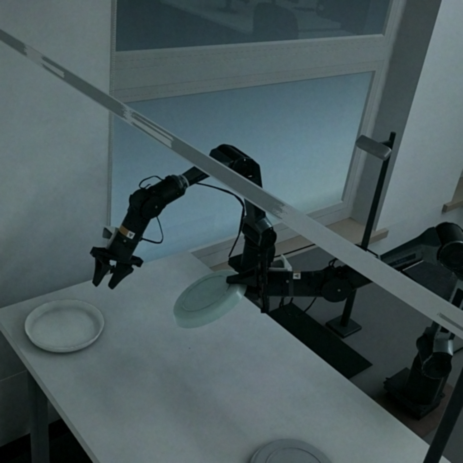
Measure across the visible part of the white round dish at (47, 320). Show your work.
Actual size ≈ 18.5 cm
Edges: (24, 325), (103, 325)
Size in pixels = 103 - 24 = 79 px
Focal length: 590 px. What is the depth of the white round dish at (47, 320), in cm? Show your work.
Distance from the camera = focal length × actual size / size in pixels = 590 × 18.5 / 79 = 138.2 cm
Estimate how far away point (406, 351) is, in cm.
160.1
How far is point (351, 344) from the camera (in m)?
1.598
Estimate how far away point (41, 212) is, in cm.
159.3
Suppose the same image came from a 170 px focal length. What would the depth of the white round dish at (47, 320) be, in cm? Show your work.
Distance from the camera = focal length × actual size / size in pixels = 170 × 18.5 / 79 = 39.8 cm
